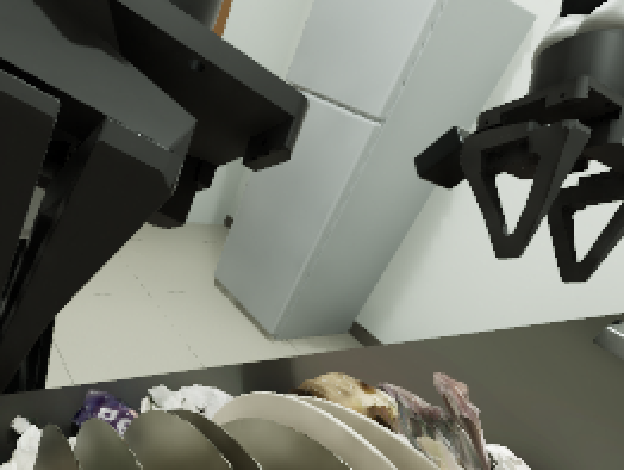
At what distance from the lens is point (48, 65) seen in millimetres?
86

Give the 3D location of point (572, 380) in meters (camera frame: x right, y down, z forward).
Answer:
(0.464, 0.308, 1.072)

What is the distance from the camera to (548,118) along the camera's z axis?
396 mm

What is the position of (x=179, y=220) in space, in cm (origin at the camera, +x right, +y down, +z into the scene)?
(-4.5, -0.4, 15.1)

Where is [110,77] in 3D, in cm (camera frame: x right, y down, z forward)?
(-4.2, -3.1, 9.5)

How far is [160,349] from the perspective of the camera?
1.91 meters

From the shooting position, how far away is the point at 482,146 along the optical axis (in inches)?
15.08

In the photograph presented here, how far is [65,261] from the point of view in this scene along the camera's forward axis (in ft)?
0.30

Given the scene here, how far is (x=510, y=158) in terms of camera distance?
376 mm

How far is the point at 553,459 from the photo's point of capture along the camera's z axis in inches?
29.98

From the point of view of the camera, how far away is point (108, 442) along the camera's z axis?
0.492ft

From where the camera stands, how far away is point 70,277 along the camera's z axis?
0.304 feet
